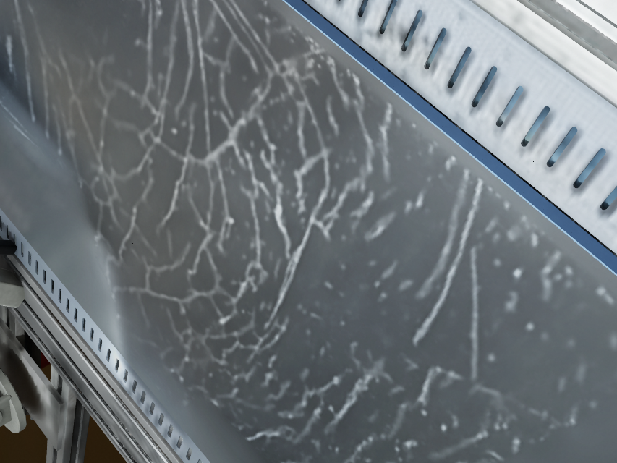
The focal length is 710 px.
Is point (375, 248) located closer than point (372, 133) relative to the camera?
No

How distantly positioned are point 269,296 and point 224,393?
105 mm

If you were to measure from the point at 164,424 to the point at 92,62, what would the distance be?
0.878 ft

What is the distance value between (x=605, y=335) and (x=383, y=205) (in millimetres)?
94

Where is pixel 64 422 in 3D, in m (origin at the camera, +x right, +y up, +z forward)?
(-0.242, -0.189, 0.706)

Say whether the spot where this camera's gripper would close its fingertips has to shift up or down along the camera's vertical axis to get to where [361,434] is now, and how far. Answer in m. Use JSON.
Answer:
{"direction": "down", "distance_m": 0.083}

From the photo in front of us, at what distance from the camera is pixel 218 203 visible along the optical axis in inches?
14.22

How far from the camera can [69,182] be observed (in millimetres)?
472

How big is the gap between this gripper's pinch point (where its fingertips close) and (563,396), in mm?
199

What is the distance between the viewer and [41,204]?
0.519m

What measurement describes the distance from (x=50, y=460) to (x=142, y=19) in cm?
61.2

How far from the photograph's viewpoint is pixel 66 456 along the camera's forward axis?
2.511 feet

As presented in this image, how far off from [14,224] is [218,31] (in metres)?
0.340

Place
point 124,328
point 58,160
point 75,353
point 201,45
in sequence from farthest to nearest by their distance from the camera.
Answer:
point 75,353
point 124,328
point 58,160
point 201,45

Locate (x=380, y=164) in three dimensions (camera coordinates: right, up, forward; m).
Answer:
(0.028, 0.026, 0.274)

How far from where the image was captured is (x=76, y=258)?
0.514m

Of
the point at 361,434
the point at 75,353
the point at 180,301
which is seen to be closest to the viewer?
the point at 361,434

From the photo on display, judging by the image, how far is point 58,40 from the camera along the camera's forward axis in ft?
1.344

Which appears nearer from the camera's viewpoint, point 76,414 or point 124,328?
point 124,328

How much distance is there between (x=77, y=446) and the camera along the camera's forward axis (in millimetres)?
772

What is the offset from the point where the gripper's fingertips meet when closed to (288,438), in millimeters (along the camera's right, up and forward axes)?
(-8, -100, 317)

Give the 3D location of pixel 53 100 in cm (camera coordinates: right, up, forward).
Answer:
(-15.8, 8.1, 44.2)

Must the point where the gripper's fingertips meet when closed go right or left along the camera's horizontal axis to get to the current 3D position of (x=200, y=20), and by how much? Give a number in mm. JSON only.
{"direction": "left", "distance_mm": 45}

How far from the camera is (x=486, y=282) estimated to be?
260 mm

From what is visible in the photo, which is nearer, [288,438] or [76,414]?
[288,438]

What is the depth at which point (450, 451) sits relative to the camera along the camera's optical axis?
0.311 meters

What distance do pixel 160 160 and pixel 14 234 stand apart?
26.4 centimetres
